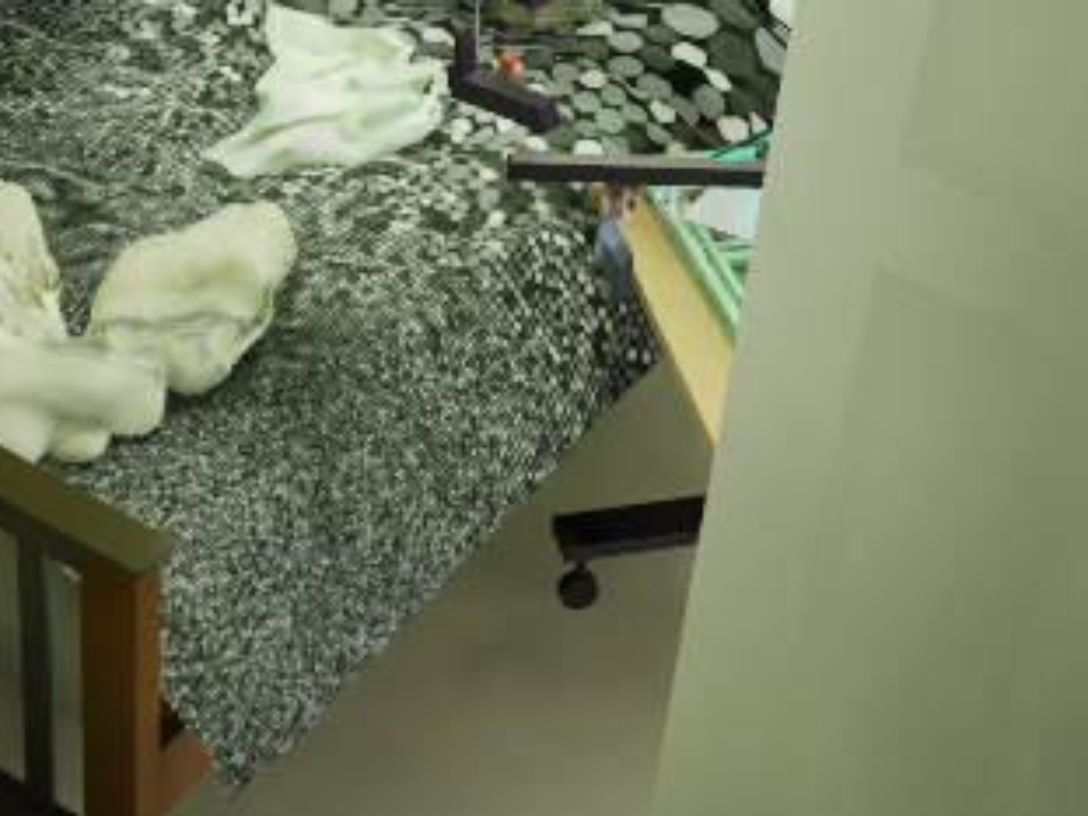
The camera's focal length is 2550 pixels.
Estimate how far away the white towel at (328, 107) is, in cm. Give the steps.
True size ≈ 24.3 cm
Opposite edges: (255, 93), (433, 129)
Size in the image = √((433 − 255)² + (129 − 93)²) = 182 px
Depth = focal length × true size / size in the image = 2550 × 24.3 / 182 = 340.5 cm
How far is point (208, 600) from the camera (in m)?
2.80
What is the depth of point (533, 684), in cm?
369.2
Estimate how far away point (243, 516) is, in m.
2.87
